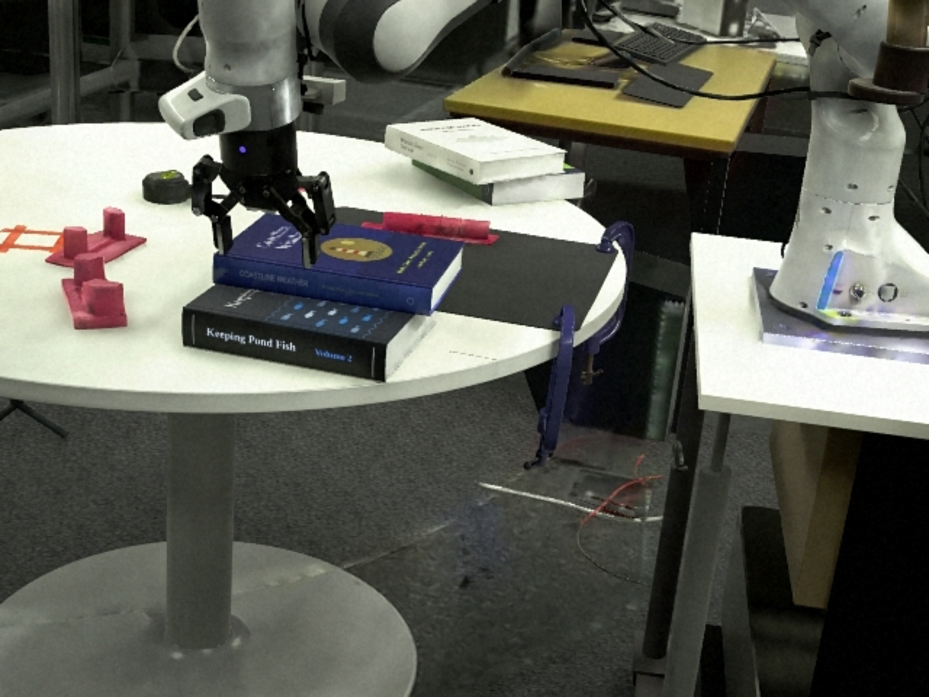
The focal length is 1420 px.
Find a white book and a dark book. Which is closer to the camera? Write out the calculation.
White book: pixel (488, 145), depth: about 224.5 cm
Dark book: pixel (264, 315), depth: about 156.1 cm
Depths: 156.1 < 224.5
Closer to the camera: dark book
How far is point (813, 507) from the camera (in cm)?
163.9
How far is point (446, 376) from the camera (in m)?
1.584
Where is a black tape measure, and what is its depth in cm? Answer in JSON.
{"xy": [163, 186], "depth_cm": 206.4}
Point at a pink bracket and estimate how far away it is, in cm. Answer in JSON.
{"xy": [99, 301], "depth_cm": 160.6}
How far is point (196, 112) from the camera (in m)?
1.308
